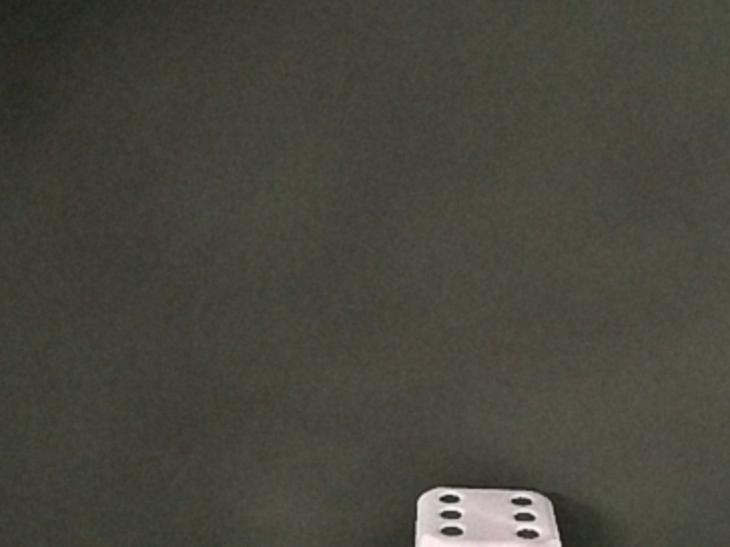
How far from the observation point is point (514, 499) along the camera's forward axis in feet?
0.510

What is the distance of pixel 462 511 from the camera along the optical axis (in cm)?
15.2

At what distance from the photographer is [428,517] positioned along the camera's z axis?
15.0cm

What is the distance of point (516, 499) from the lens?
156mm

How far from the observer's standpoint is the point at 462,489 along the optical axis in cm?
15.7
